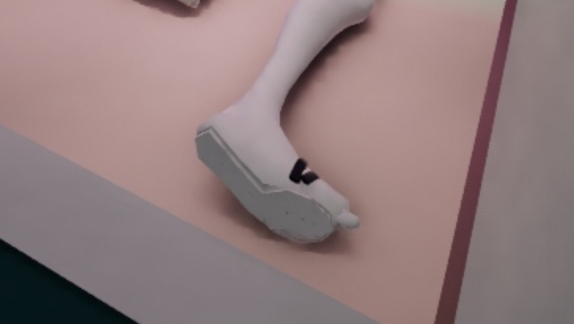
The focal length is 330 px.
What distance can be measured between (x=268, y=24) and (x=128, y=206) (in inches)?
5.76

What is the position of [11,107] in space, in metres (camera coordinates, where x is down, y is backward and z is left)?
(-0.030, -0.184, 0.150)

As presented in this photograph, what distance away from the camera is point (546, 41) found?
0.159 m

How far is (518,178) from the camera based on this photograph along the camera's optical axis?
5.19 inches

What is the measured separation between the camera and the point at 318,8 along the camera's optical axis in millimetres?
180

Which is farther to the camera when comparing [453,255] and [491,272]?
[453,255]

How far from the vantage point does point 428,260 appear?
5.86 inches

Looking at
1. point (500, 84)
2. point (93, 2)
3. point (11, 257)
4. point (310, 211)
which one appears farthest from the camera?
point (93, 2)

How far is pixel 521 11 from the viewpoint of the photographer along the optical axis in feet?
0.729

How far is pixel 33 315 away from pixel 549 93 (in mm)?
237

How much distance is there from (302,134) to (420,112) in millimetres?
72

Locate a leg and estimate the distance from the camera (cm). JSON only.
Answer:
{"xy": [288, 194], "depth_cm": 13.3}

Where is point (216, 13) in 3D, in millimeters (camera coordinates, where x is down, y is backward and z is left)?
(-105, -227, 49)

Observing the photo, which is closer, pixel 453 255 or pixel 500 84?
pixel 453 255

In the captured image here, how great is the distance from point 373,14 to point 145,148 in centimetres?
17.9

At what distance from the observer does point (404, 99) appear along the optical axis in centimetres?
19.3

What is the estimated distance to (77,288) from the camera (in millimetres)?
152

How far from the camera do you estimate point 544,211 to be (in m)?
0.106
